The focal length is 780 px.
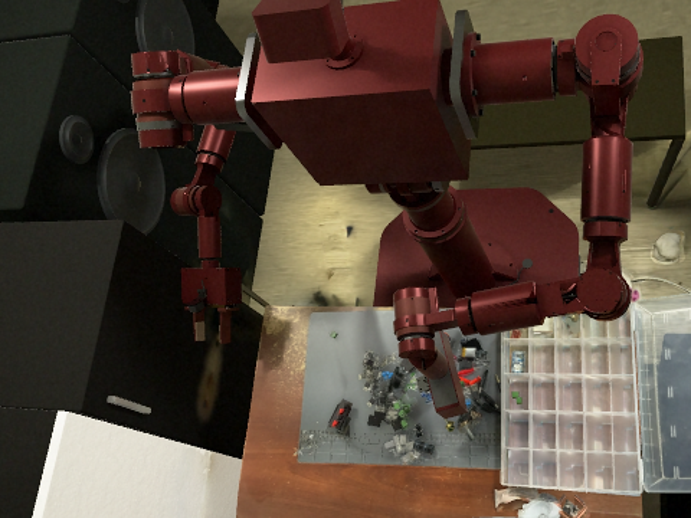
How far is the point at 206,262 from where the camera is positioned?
5.265 ft

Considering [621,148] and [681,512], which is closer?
[621,148]

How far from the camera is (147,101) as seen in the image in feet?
4.474

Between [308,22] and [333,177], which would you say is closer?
[308,22]

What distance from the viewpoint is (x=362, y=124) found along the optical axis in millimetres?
1240

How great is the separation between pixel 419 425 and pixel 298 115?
2.130ft

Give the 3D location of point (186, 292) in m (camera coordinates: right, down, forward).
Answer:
(-0.332, 0.071, 1.643)

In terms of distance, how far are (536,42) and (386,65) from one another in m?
0.223

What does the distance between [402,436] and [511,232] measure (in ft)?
2.773

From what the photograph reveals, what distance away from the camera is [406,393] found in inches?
61.15

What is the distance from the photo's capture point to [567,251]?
6.859 ft

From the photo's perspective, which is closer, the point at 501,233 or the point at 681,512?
the point at 681,512

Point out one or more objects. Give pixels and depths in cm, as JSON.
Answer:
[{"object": "gray work mat", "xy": [484, 451], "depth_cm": 146.6}, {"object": "plastic bag", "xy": [503, 494], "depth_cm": 141.1}]

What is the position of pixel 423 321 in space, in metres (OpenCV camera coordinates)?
(0.119, 0.095, 1.185)

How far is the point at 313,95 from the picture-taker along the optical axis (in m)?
1.183

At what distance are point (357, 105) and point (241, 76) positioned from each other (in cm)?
21.2

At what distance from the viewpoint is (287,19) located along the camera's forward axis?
1.007 m

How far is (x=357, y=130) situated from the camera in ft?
4.130
